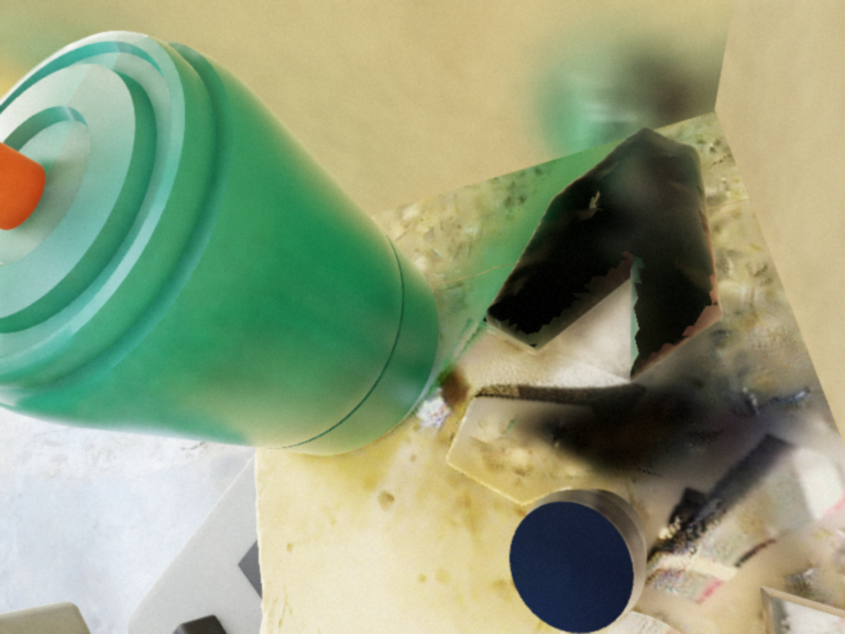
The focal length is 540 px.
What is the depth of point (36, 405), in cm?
29.3
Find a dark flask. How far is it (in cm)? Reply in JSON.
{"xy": [563, 547], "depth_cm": 29.1}
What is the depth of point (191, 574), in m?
1.027
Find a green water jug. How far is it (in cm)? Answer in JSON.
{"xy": [177, 287], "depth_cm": 27.4}
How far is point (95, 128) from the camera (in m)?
0.293
